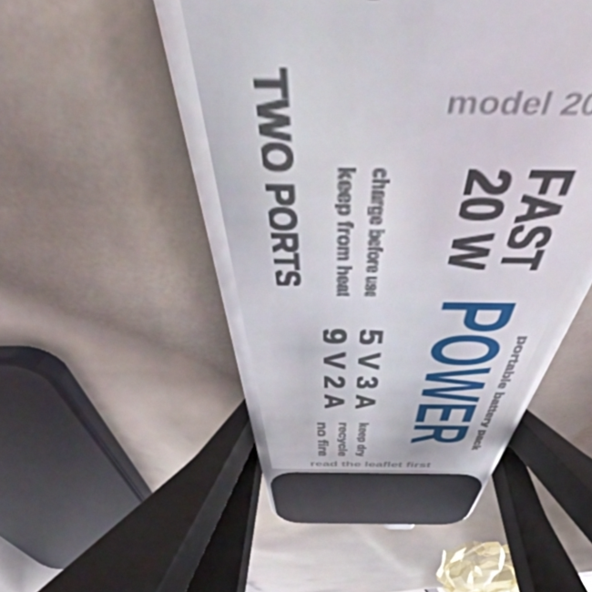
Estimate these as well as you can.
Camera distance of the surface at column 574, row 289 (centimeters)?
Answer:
Its depth is about 6.2 centimeters.
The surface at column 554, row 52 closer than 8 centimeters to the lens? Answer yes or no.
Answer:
Yes
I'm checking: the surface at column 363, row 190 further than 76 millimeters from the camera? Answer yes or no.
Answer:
No
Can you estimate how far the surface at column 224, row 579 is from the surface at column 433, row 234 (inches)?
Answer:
It comes to 3.6 inches.
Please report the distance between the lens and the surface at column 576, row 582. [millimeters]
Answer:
Its depth is about 74 millimeters.
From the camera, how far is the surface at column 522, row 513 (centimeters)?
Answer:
The camera is 8.5 centimeters from the surface at column 522, row 513.
